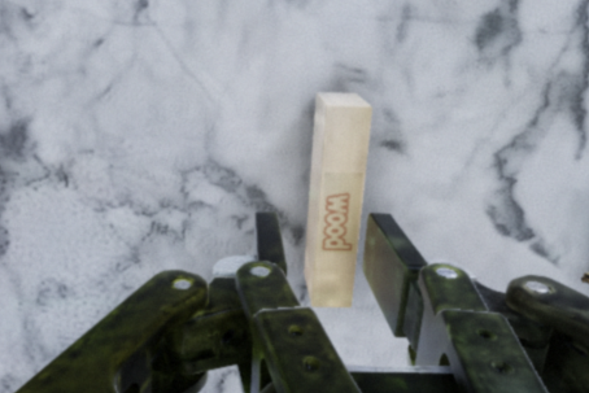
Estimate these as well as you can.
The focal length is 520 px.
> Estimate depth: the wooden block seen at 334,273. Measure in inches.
About 7.3 in
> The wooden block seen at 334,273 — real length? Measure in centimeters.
About 7.7 cm
